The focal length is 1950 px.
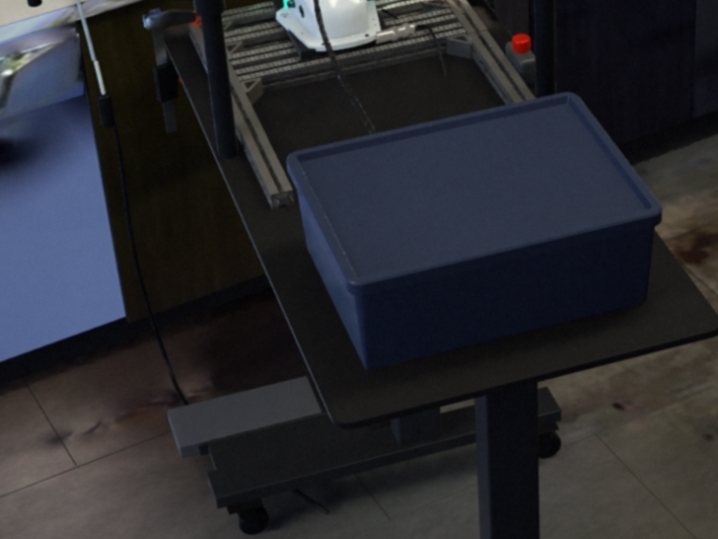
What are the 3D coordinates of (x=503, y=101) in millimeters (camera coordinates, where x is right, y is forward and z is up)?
(252, 3395, 293)

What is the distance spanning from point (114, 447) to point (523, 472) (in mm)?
1126

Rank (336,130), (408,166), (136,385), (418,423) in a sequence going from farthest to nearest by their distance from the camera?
(136,385) > (418,423) > (336,130) > (408,166)

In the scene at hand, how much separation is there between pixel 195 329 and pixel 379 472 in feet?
2.009

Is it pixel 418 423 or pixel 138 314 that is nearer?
pixel 418 423

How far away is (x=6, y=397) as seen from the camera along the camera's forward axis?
4.038m

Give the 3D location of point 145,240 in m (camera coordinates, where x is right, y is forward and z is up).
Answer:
(-0.432, 3.953, 0.059)

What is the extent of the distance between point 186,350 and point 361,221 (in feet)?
4.379

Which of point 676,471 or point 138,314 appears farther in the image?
point 138,314

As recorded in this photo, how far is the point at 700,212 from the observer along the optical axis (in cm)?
439.3

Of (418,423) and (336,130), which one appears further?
(418,423)

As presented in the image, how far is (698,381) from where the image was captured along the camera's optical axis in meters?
3.934

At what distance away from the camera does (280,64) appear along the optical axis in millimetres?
3473

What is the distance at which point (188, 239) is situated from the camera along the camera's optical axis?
400.4 centimetres

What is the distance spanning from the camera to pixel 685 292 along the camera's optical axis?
2.937 m

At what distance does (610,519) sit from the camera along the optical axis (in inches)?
143.31

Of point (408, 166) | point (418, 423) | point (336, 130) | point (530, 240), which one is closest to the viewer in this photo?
point (530, 240)

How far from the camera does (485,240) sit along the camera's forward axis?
280.3cm

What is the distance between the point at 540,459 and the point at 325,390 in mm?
1066

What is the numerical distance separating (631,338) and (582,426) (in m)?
1.011

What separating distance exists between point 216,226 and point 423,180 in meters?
1.155

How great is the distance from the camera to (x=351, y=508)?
3.709m

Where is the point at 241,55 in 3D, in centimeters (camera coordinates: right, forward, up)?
(-21.2, 350.5, 38.3)
